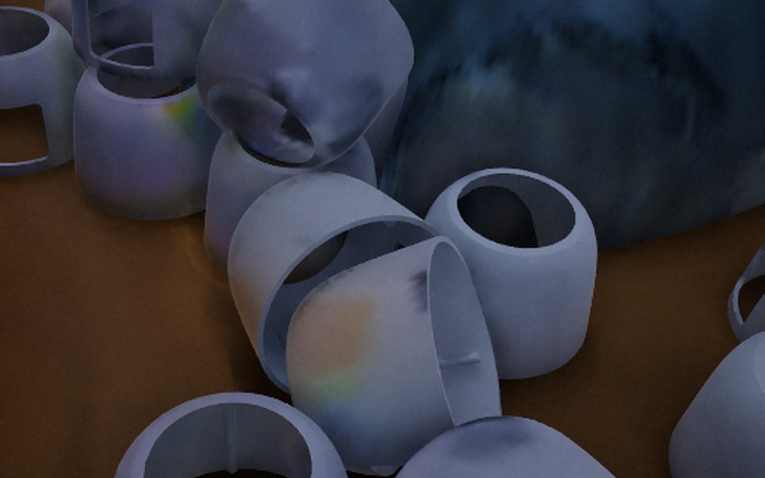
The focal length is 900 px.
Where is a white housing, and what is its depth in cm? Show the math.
Pixel: (553, 324)
Endpoints: (484, 170), (572, 358)
Span in the image = √((572 − 484)² + (358 − 170)²) = 208 px
Actual span ≈ 7.2 cm
Distance = focal length × actual span / span in the image = 900 × 7.2 / 208 = 31.2 cm
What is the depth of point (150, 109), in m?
0.328
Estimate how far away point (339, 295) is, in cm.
24.5
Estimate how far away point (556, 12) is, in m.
0.317
